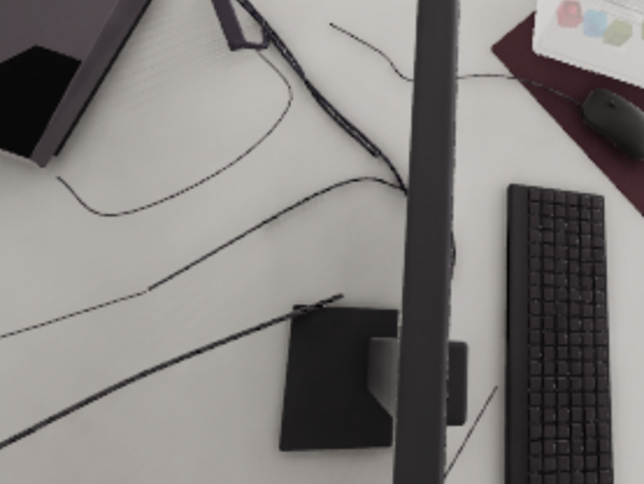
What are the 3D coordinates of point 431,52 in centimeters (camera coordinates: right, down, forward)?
(5.8, -9.5, 22.6)

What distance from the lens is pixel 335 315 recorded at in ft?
1.841

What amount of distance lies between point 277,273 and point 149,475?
23.8cm

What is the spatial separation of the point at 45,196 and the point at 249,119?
0.223 meters

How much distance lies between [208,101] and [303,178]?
0.467 feet

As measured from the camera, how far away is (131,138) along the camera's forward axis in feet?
2.014

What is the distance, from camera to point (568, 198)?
0.571 metres

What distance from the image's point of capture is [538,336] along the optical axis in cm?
53.7

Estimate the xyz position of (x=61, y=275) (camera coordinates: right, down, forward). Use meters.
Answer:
(-0.247, 0.036, 0.585)

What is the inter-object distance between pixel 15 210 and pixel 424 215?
1.702ft

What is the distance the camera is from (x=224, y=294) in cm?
57.8

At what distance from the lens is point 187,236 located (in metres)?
0.591

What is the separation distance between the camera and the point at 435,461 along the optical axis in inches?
7.40

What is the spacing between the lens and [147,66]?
0.631m

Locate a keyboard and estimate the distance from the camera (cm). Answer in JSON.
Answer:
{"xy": [561, 236], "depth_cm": 56.2}
